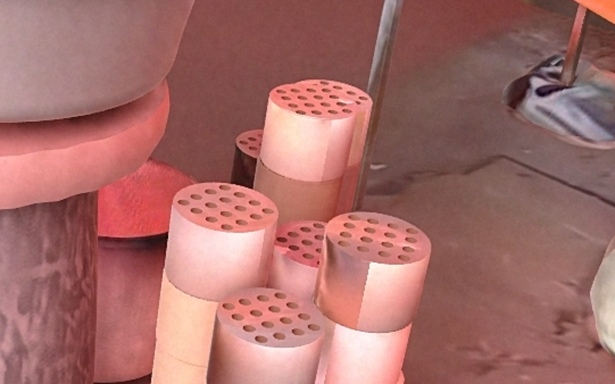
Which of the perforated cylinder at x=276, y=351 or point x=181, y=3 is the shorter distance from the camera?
the perforated cylinder at x=276, y=351

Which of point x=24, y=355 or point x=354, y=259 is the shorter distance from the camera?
point x=354, y=259

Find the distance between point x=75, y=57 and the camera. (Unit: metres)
1.23 m

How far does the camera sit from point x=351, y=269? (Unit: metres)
1.20 m

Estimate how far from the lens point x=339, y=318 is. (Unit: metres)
1.22 m

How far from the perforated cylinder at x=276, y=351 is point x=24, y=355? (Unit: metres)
0.44 m

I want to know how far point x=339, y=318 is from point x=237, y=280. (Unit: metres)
0.10 m

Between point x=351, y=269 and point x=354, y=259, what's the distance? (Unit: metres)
0.01 m

